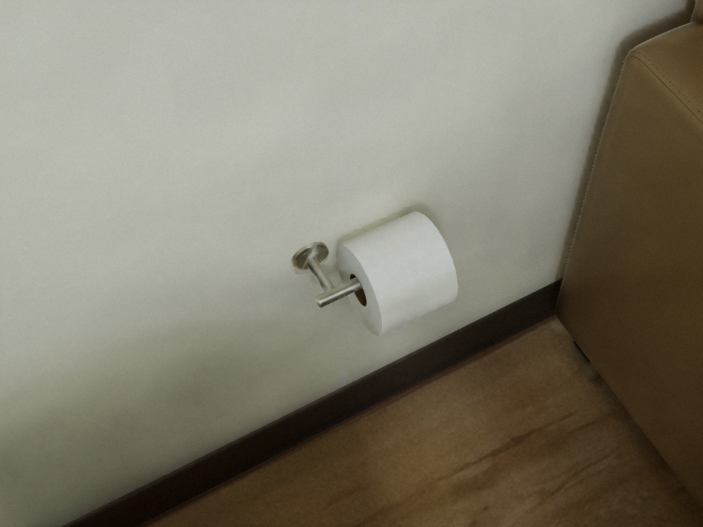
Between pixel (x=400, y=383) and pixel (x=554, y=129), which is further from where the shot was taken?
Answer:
pixel (x=400, y=383)
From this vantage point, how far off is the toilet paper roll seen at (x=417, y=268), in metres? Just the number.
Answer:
1.41
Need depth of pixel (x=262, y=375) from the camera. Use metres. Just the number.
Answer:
1.64
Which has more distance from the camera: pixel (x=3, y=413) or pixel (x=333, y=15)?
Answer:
pixel (x=3, y=413)
